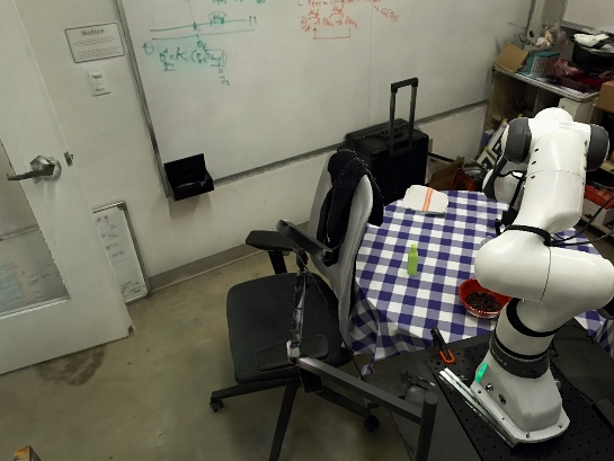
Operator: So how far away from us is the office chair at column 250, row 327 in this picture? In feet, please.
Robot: Approximately 6 ft.
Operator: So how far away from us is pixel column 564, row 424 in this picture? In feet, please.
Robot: Approximately 3 ft.
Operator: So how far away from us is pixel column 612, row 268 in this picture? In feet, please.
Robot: Approximately 3 ft.
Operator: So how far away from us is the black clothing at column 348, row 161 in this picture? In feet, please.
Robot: Approximately 6 ft.
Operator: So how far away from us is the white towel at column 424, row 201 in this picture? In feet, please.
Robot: Approximately 7 ft.
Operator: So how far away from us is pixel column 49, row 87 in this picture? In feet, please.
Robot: Approximately 7 ft.
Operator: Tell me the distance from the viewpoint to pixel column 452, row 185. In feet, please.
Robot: Approximately 10 ft.
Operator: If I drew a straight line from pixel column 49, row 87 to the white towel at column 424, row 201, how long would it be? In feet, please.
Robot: Approximately 5 ft.
